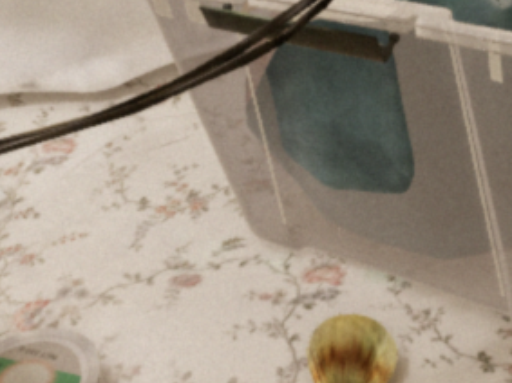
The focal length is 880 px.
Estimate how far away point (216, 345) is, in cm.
64.4
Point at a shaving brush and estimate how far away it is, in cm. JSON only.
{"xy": [348, 382], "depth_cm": 56.9}
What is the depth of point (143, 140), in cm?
88.5
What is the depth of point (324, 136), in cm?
62.4
